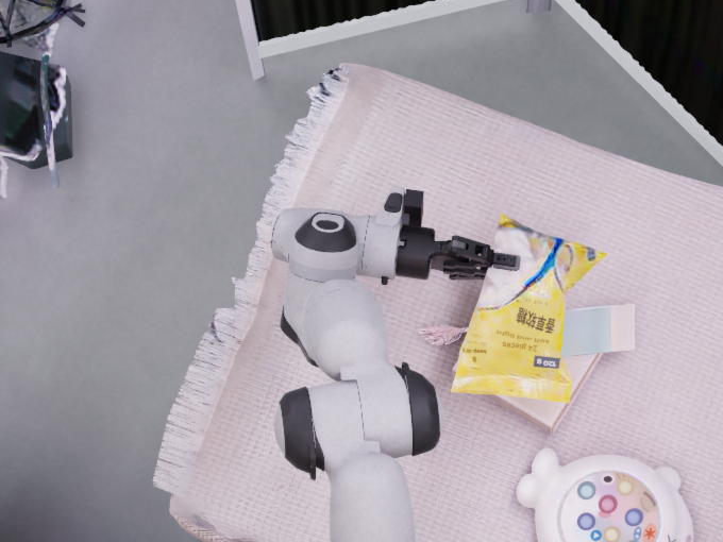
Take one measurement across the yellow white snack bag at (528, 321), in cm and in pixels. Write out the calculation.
Actual size ≈ 23.8 cm
Edge pixels: (509, 396), (550, 236)
Size in the image = sqrt((550 - 509)^2 + (396 - 236)^2) = 165 px
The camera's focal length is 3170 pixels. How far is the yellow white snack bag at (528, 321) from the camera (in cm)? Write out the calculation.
Distance from the camera = focal length * actual size / size in the image = 3170 * 23.8 / 165 = 457.2 cm
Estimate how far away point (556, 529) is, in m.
4.508
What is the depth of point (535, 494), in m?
4.535
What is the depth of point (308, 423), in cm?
406.7
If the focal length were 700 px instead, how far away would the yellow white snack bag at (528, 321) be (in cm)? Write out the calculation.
Distance from the camera = focal length * actual size / size in the image = 700 * 23.8 / 165 = 101.0 cm
